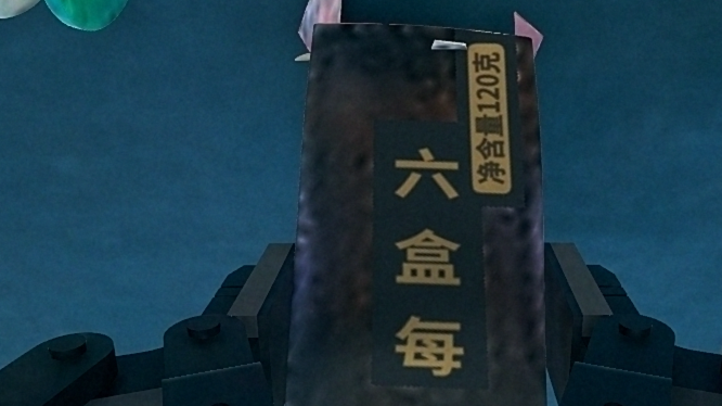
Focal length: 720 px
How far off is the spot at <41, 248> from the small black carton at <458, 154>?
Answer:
6.7 inches
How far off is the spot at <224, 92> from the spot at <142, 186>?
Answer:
1.9 inches
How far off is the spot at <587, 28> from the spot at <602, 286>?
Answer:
3.1 inches
